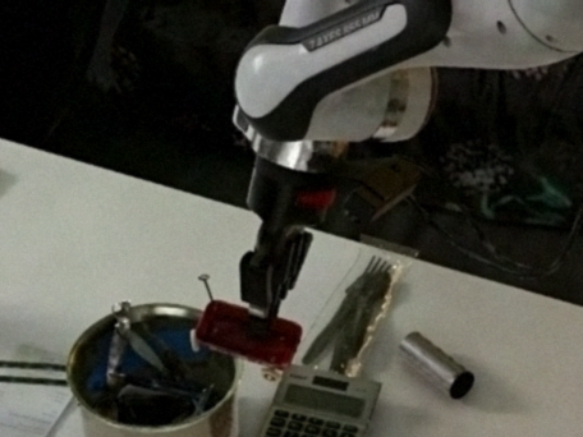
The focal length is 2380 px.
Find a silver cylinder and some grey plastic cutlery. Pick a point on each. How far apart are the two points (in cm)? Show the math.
Silver cylinder: pixel (453, 381), depth ≈ 240.0 cm
Grey plastic cutlery: pixel (380, 267), depth ≈ 254.3 cm
Difference across the image ≈ 13.5 cm
Depth difference = 254.3 - 240.0 = 14.3 cm
Total distance = √(difference across the image² + depth difference²) = √(13.5² + 14.3²) = 19.7 cm
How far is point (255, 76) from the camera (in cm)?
202.5
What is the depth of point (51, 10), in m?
2.924
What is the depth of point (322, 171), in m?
2.170
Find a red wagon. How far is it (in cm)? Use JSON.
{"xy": [221, 323], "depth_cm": 227.7}
